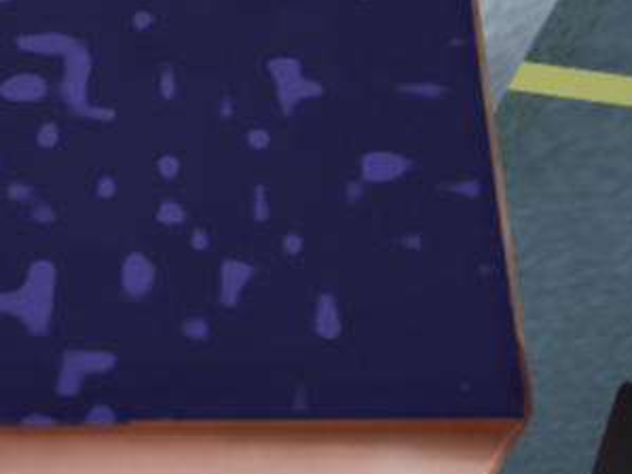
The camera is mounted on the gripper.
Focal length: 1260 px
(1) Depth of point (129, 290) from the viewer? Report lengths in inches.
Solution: Looks like 4.6 inches.
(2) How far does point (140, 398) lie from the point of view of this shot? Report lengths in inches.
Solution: It's roughly 4.4 inches from the lens.
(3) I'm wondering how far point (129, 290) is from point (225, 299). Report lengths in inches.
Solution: About 0.4 inches.
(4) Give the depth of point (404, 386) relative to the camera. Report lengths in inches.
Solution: Its depth is about 4.5 inches.
